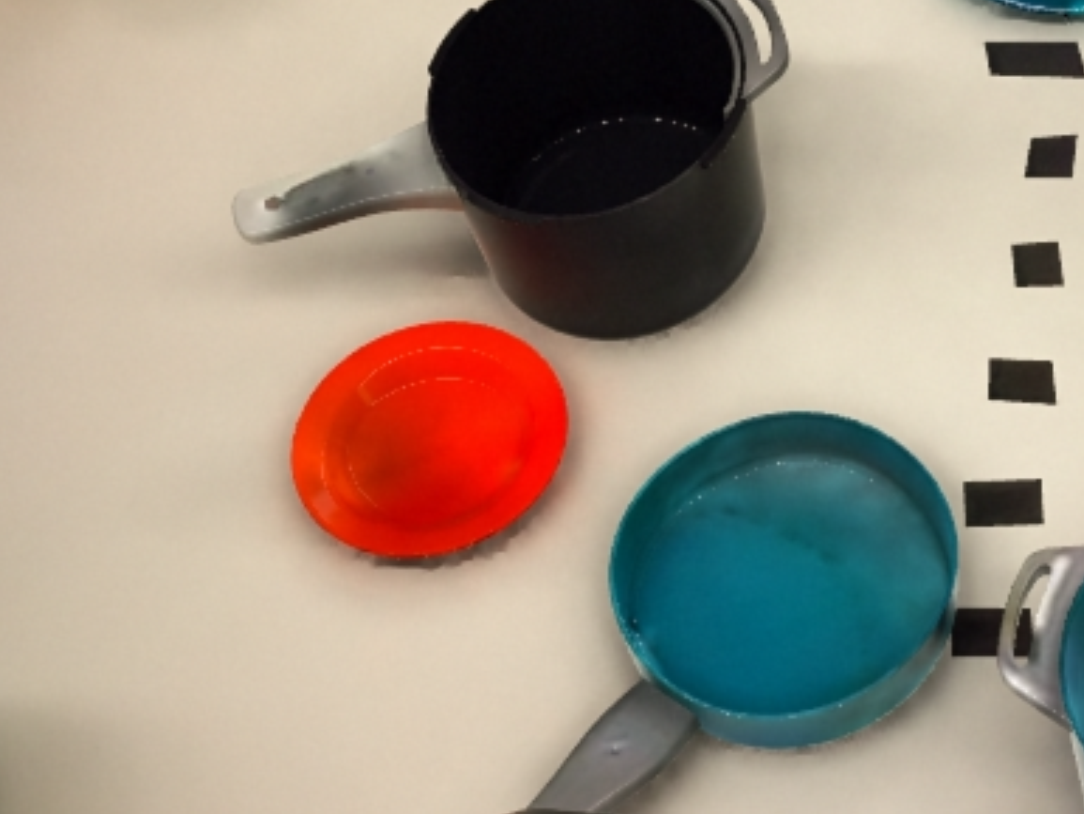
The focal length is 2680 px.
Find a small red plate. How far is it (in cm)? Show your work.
Pixel: (480, 454)
Endpoints: (295, 484), (562, 395)
Size in pixels = sqrt((562 - 295)^2 + (484 - 395)^2) = 281 px
Actual size: about 9.6 cm
Distance = focal length * actual size / size in pixels = 2680 * 9.6 / 281 = 91.6 cm
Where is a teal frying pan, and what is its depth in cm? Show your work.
Pixel: (817, 606)
Endpoints: (608, 586), (917, 686)
Size in pixels = sqrt((917 - 608)^2 + (686 - 586)^2) = 325 px
Actual size: about 10.7 cm
Distance = focal length * actual size / size in pixels = 2680 * 10.7 / 325 = 88.2 cm
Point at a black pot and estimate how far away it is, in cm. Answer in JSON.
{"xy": [581, 136], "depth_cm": 101.9}
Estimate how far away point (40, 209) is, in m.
1.03
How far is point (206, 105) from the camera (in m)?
1.05
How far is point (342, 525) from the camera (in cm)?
91.2
